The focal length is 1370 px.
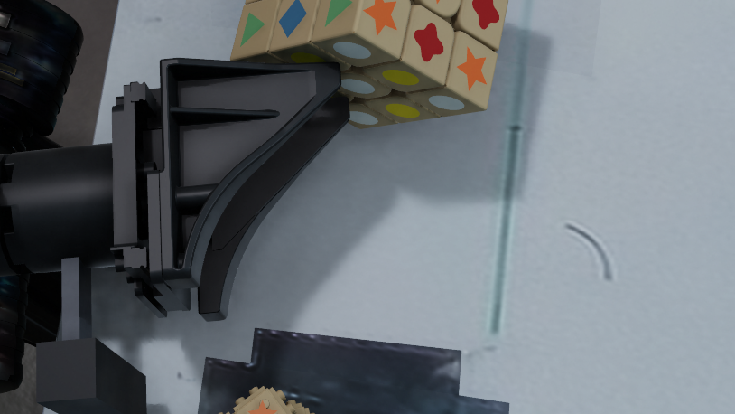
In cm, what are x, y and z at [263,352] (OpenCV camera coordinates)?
(-5.2, 7.3, 68.8)

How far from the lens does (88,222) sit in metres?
0.607

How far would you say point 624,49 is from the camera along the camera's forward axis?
73.8cm

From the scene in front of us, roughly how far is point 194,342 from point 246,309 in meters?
0.031

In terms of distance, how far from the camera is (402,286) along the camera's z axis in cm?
70.0

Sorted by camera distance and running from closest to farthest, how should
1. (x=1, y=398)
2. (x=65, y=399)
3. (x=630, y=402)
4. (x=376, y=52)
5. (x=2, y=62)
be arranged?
(x=65, y=399), (x=376, y=52), (x=630, y=402), (x=2, y=62), (x=1, y=398)

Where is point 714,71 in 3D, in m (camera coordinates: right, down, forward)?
(0.186, -0.072, 0.736)

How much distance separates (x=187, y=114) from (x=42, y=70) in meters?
0.409

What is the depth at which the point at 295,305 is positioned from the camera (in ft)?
2.281

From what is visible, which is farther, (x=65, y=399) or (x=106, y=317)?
(x=106, y=317)

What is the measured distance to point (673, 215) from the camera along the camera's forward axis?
0.714 meters

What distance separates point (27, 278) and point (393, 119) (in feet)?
1.286

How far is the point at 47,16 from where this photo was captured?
978mm

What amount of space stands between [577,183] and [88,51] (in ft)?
3.067

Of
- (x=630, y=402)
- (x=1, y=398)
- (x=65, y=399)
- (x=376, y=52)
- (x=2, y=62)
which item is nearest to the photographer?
(x=65, y=399)

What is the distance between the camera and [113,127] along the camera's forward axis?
60.6 cm

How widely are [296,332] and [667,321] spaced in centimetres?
18.9

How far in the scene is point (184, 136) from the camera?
61.2cm

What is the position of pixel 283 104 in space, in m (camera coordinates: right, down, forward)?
(-0.038, -0.046, 0.615)

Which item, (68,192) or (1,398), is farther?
(1,398)

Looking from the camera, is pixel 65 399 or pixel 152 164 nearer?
pixel 65 399

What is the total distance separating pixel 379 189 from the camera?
2.339 ft

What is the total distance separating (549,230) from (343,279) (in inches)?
4.31
